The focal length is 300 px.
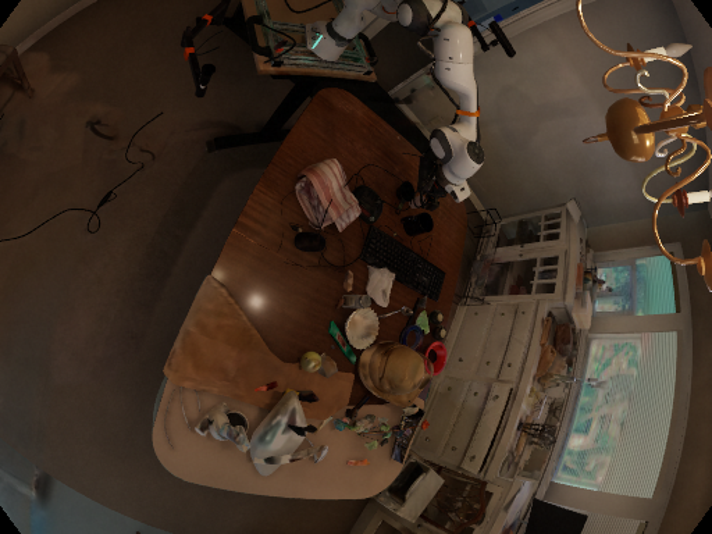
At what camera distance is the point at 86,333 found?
3.348 ft

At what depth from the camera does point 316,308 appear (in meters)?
0.93

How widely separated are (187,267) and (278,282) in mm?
842

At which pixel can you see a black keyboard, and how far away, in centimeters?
(416, 273), 117.7 centimeters

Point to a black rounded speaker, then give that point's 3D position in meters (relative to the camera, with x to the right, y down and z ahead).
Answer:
(360, 193), at (0.017, -0.257, 1.019)

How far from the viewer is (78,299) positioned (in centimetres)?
101.0

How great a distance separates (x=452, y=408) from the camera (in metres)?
2.02

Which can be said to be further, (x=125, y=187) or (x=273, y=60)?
(x=125, y=187)

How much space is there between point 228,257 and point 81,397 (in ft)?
4.17

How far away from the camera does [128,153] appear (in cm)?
119.8

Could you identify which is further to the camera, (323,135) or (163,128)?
(163,128)

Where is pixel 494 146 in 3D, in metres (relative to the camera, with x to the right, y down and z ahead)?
(1.259, -1.094, 2.331)

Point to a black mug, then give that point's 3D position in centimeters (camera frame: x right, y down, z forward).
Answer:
(415, 228), at (23.3, -15.1, 114.1)

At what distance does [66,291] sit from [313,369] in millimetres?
1348

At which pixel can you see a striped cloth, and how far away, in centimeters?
(330, 173), 90.4 centimeters

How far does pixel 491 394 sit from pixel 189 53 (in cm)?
239.0

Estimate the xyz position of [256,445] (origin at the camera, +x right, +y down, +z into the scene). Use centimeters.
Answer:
(-27.8, 50.0, 68.9)

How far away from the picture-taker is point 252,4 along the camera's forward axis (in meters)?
0.86

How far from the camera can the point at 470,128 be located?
798 millimetres

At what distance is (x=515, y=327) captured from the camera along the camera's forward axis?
6.737 ft

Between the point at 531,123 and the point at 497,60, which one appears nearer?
the point at 497,60

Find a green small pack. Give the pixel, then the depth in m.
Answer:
(337, 334), 0.948 m
